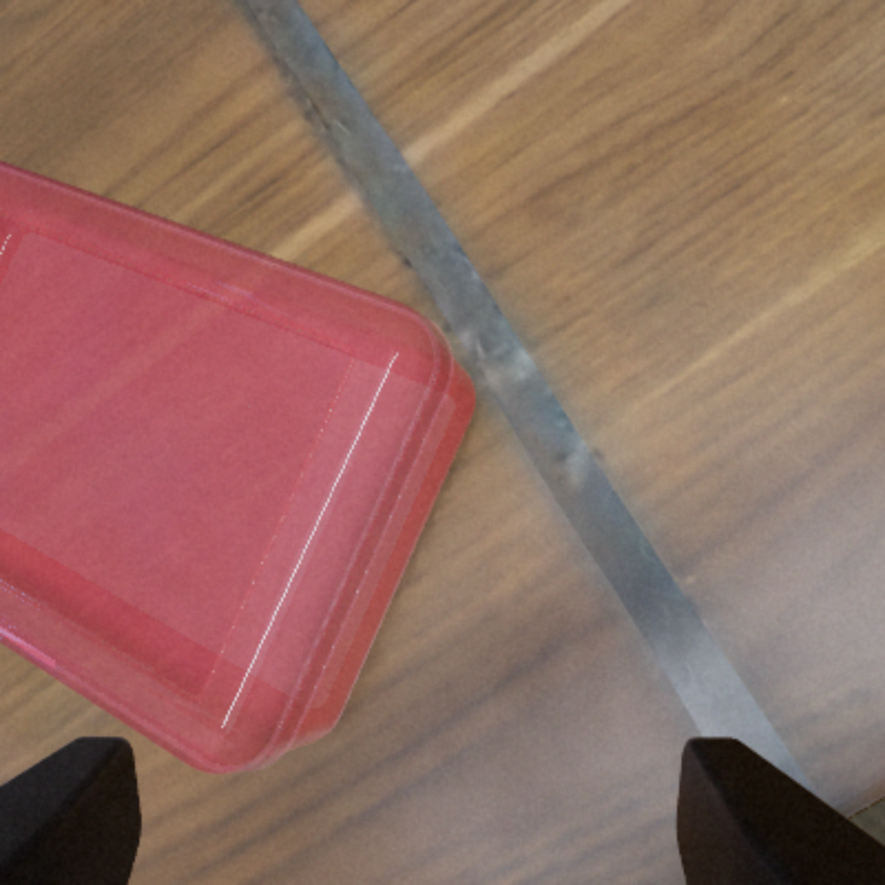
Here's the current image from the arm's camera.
For a straight-on approach to the point at (x=372, y=248), shift the end effector 2cm left and 3cm up.
For alignment with the translucent pink container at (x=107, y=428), the direction of travel is left.
With respect to the fingers, the point at (x=855, y=810) is located on the right.
Compared with the fingertips, the point at (x=753, y=576) sits off to the side by 8cm right.
